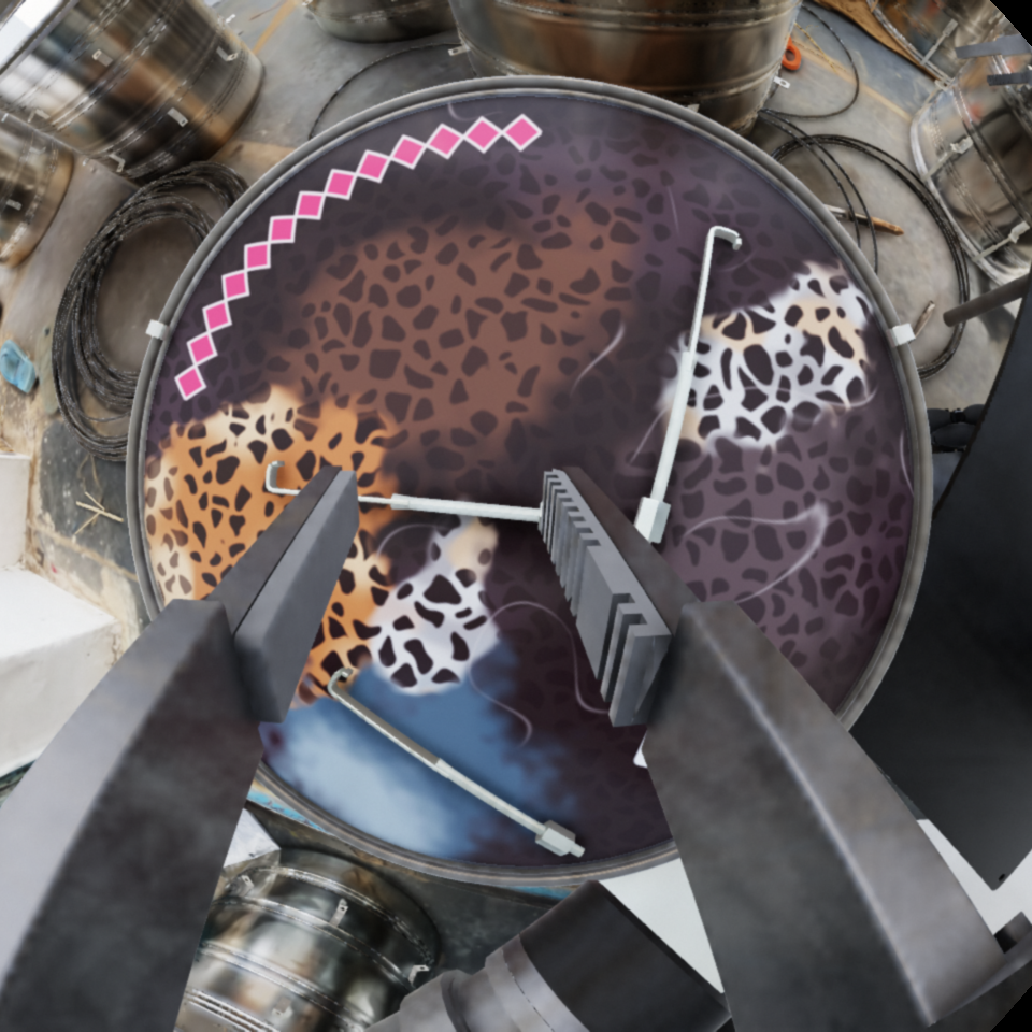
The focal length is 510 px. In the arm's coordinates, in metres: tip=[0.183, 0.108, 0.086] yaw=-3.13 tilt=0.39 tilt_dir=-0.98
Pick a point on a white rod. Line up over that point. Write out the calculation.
White rod: pixel (654, 521)
Spot straight below the gripper: (512, 490)
Gap right in the picture ≈ 0.057 m
Gap up in the picture ≈ -0.012 m
Picture right, in the arm's axes = (cos(yaw), sin(yaw)) = (cos(-3.13), sin(-3.13)) = (-1.000, -0.012)
Picture up, in the arm's axes = (-sin(yaw), cos(yaw)) = (0.012, -1.000)
Move = gap right × picture right + gap up × picture up = 0.057 × (-1.000, -0.012) + (-0.012) × (0.012, -1.000) = (-0.057, 0.011) m
New position = tip + move = (0.183, 0.108) + (-0.057, 0.011) = (0.126, 0.119) m
Length of the move = √((-0.057)² + 0.011²) = 0.058 m
Lined up before the move (within 0.02 m)? 0.058 ≥ 0.02, so no
